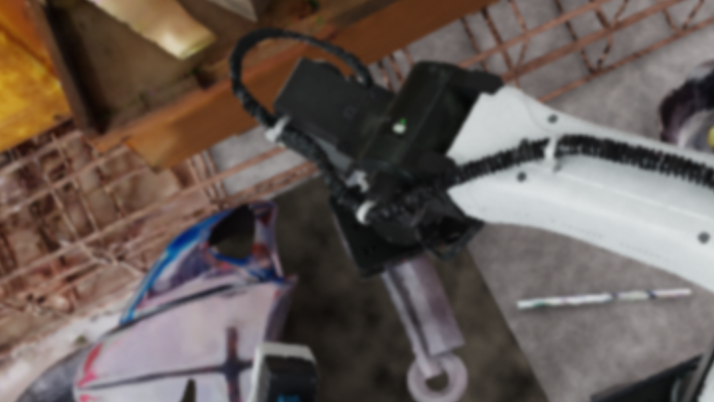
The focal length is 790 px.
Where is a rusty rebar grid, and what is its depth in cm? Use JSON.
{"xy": [220, 177], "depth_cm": 89.9}
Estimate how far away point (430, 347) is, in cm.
67.2
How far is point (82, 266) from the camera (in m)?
0.983
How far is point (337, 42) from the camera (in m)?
0.730
